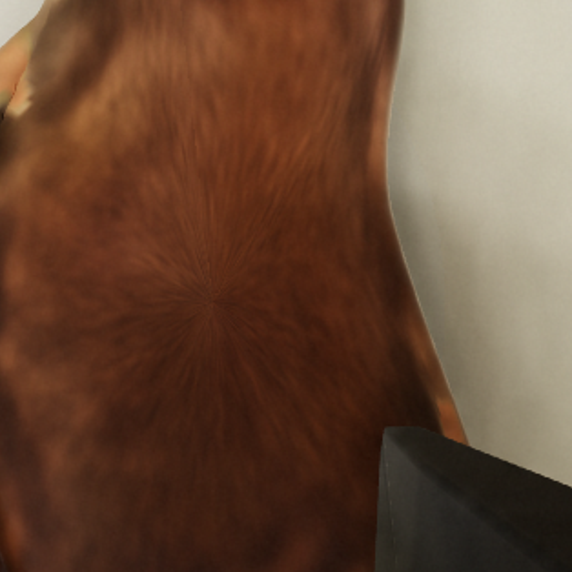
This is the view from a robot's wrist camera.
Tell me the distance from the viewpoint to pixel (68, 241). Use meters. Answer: around 0.151 m
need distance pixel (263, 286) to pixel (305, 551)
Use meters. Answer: around 0.032 m
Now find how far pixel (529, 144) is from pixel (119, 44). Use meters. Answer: around 0.060 m
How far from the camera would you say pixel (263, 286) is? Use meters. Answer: around 0.150 m
